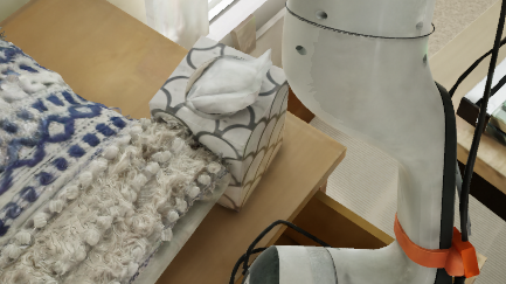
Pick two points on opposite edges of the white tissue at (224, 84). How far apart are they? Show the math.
True span ≈ 8.0 cm
Opposite edges: (189, 92), (263, 77)
Span in pixels = √((263 − 189)² + (92 − 77)²) = 76 px
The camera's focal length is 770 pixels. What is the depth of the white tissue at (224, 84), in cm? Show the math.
Distance = focal length × true span / span in pixels = 770 × 8.0 / 76 = 81.1 cm
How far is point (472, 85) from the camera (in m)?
0.970
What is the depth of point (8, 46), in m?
0.916
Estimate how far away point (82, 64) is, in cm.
100.7
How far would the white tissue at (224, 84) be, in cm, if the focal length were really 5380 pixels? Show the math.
Distance = focal length × true span / span in pixels = 5380 × 8.0 / 76 = 566.3 cm
